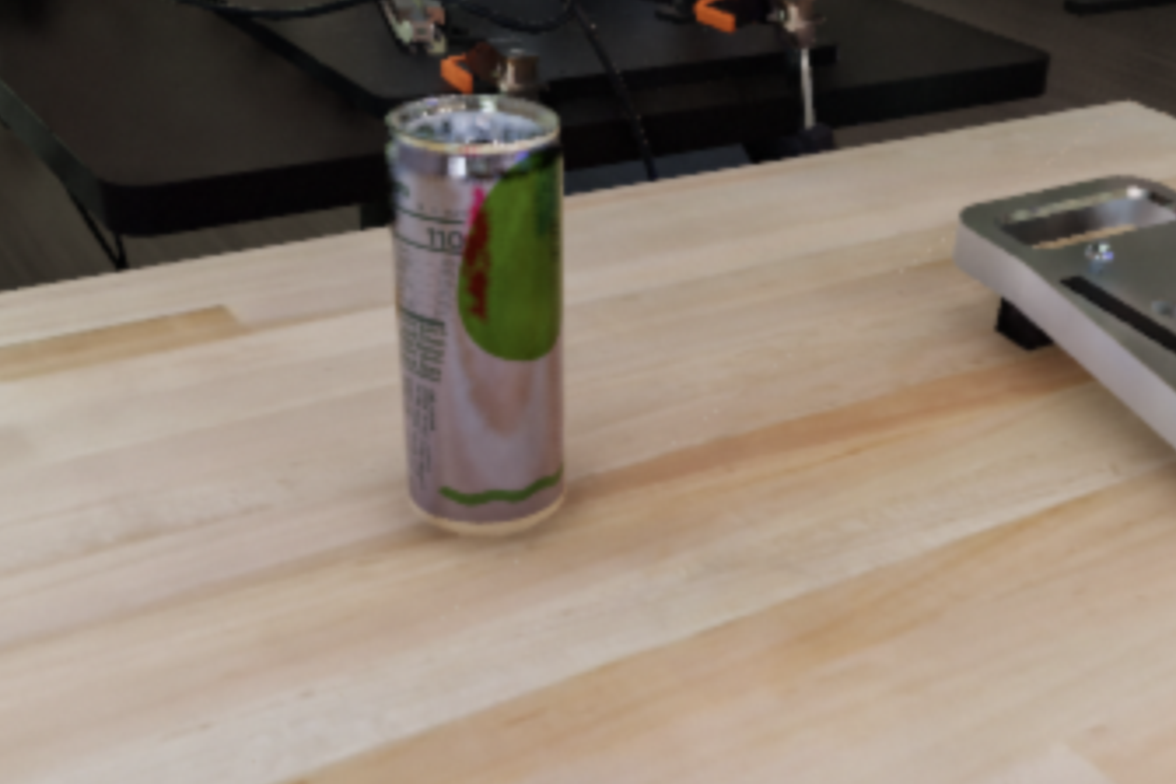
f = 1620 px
Q1. The soda can: how long, in centimetres? Answer in a sentence.
A1. The maximum extent of the soda can is roughly 14.0 centimeters.

Q2. How far should the jaws open to grab the soda can, in centimetres? Answer in a sentence.
A2. The soda can is roughly 5.1 centimeters across.

Q3. How far does the soda can lie from the point of view of this shot, in centimetres? Answer in a sentence.
A3. The camera's distance to the soda can comes out to 48.4 centimeters.

